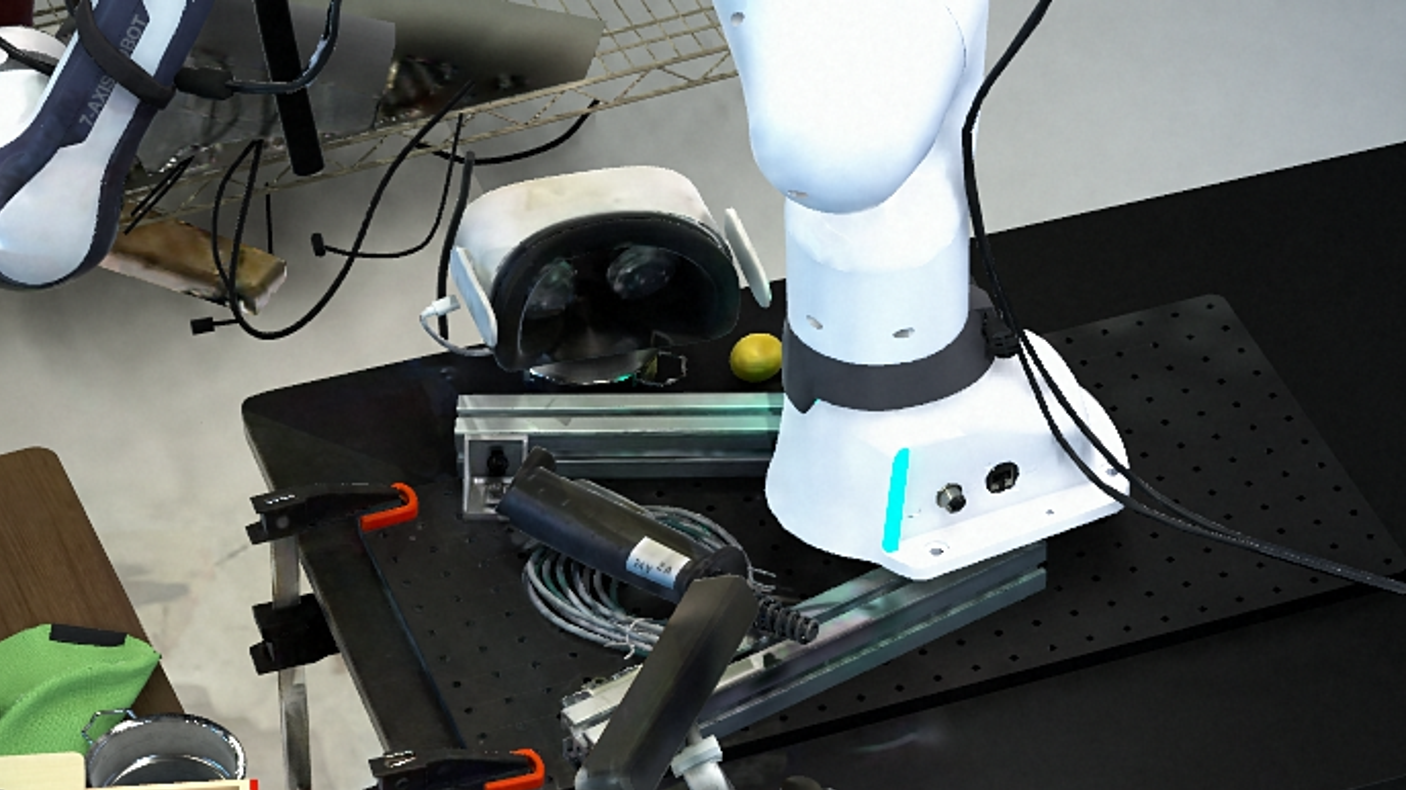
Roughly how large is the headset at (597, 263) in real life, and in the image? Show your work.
Physical size ≈ 19.2 cm
Edges: (456, 285), (748, 240)
Size in pixels = √((748 - 456)² + (285 - 240)²) = 295 px
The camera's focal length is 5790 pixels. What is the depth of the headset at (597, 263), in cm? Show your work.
Distance from the camera = focal length × physical size / size in pixels = 5790 × 19.2 / 295 = 376.8 cm
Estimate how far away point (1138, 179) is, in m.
5.166
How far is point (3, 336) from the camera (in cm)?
500.7
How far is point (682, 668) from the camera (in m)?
3.116
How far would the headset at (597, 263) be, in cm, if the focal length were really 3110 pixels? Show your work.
Distance from the camera = focal length × physical size / size in pixels = 3110 × 19.2 / 295 = 202.4 cm
